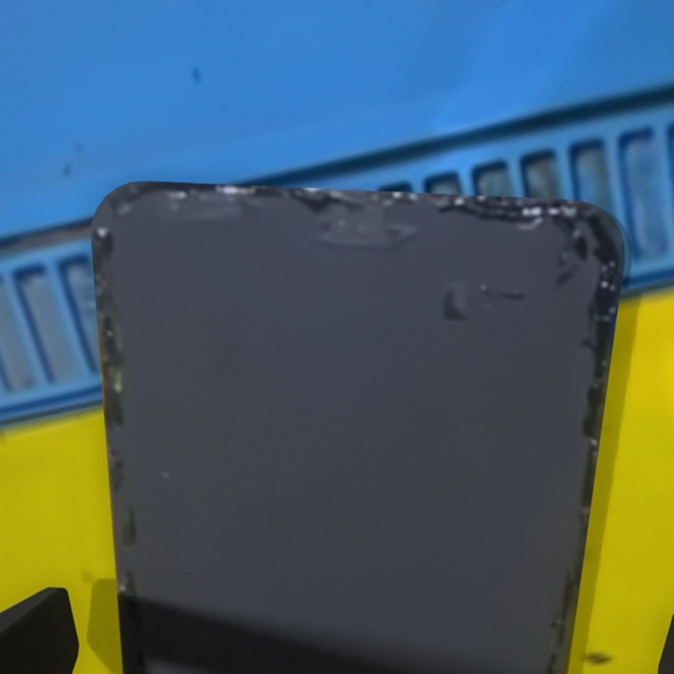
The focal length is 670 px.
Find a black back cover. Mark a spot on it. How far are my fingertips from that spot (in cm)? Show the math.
Where the fingertips would meet: pixel (368, 628), depth ≈ 10.9 cm
Black back cover: pixel (337, 450), depth ≈ 10.1 cm
Forward = object depth - fingertip depth = 10.1 - 10.9 = -0.8 cm
Right of the fingertips ≈ -0.5 cm
Down from the fingertips ≈ -3.0 cm
Straight-line distance = √(forward² + right² + down²) = √((-0.8)² + (-0.5)² + (-3.0)²) = 3.1 cm
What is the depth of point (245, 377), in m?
0.098
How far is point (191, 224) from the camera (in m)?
0.092
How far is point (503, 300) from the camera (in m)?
0.095
